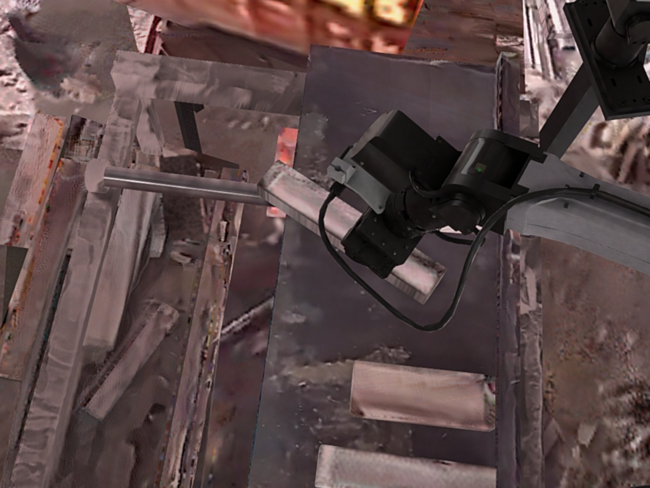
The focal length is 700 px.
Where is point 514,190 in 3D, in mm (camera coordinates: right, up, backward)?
(160, 45, -594)

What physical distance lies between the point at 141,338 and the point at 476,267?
553mm

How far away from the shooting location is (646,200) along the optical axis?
1.877 feet

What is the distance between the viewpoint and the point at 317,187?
91.6 centimetres

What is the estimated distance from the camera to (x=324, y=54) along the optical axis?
103.8cm

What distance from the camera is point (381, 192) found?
76.7 centimetres

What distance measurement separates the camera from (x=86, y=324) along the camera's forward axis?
98.0cm

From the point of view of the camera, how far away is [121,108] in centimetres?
108.1

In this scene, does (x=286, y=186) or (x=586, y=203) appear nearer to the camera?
(x=586, y=203)

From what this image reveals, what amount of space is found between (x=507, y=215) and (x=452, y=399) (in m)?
0.297

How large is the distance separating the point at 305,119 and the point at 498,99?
0.285 metres

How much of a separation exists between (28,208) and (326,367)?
2.165 ft

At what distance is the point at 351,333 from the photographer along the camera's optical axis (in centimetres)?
87.4

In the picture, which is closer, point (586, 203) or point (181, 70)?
point (586, 203)

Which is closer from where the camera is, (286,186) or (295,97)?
(286,186)

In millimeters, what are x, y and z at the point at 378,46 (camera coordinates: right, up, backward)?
(88, 323, -1151)

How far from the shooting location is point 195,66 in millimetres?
1071
